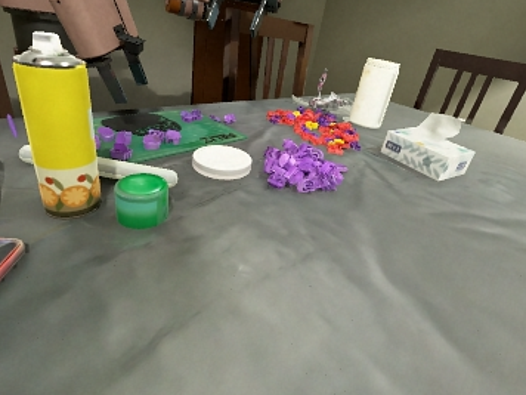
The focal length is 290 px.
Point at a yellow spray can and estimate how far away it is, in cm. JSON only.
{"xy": [48, 82], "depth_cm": 26.2}
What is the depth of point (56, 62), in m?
0.265
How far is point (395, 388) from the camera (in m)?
0.225
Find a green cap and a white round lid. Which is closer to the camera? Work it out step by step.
Green cap: at (136, 210), depth ≈ 32.4 cm
White round lid: at (234, 160), depth ≈ 49.6 cm
Depths: 32.4 < 49.6
Closer: green cap
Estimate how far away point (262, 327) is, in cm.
25.2
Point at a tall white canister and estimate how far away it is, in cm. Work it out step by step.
Location: (368, 113)
Edge pixels: (364, 126), (384, 60)
Apparent size = √((384 − 364)² + (126 − 60)²) = 69 px
Actual size ≈ 19.2 cm
Depth = focal length × actual size / apparent size = 290 × 19.2 / 69 = 80.7 cm
